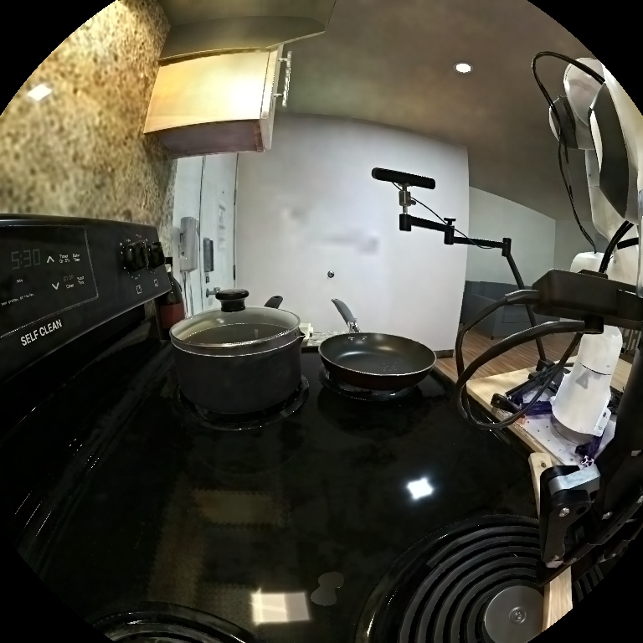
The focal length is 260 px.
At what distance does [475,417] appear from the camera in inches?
13.27

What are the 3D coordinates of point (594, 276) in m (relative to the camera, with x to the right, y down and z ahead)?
(0.158, -0.026, 0.092)

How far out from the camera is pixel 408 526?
0.180m

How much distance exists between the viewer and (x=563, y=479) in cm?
6.8

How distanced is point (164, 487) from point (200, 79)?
0.784 metres

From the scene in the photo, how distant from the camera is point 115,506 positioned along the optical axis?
15.7cm

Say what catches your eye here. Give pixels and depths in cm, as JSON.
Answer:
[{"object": "dark grey pot", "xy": [270, 374], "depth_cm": 32.9}, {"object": "pan", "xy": [379, 372], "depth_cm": 45.5}, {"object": "stove knob", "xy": [135, 252], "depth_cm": 34.9}]

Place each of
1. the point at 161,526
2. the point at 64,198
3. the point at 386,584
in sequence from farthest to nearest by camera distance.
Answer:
the point at 64,198, the point at 161,526, the point at 386,584

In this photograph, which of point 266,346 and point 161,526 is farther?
point 266,346

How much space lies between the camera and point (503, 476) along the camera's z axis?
0.217 meters

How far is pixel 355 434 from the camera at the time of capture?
320mm

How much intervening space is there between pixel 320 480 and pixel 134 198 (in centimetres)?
65.8

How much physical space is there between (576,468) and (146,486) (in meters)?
0.350

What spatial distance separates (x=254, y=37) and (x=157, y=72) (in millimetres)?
260

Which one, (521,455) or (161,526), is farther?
(521,455)

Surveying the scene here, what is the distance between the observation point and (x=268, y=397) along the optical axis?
0.334 metres

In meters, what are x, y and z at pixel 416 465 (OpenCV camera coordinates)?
(0.110, 0.166, 0.260)

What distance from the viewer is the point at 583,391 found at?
35.2cm
